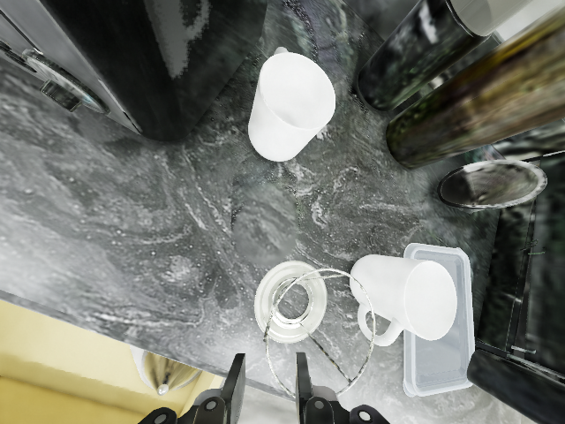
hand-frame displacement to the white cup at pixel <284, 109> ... Right 1 cm, up 26 cm, forward 9 cm
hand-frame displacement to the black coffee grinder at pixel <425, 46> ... Right 19 cm, up 32 cm, forward 6 cm
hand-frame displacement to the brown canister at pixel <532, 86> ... Right 24 cm, up 23 cm, forward 2 cm
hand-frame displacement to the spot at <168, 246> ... Left 12 cm, up 8 cm, forward 7 cm
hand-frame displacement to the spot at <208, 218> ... Left 8 cm, up 11 cm, forward 8 cm
